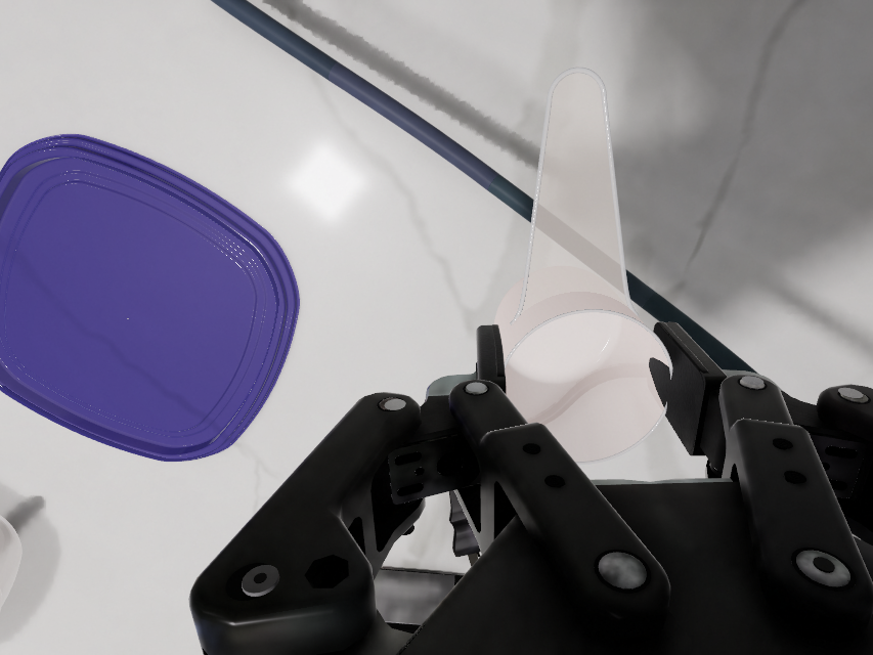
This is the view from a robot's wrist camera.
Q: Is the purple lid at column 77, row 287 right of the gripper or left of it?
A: The purple lid at column 77, row 287? left.
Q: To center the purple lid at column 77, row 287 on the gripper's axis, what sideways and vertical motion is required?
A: To center the purple lid at column 77, row 287 on the tool axis, the gripper moves 247 millimetres to the left and 29 millimetres down.
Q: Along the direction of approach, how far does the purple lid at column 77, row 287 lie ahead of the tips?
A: About 141 millimetres.
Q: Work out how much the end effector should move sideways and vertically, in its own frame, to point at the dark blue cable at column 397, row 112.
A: You'd move 61 millimetres to the left and 63 millimetres up.
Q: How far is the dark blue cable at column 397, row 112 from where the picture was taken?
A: I'd estimate 235 millimetres.
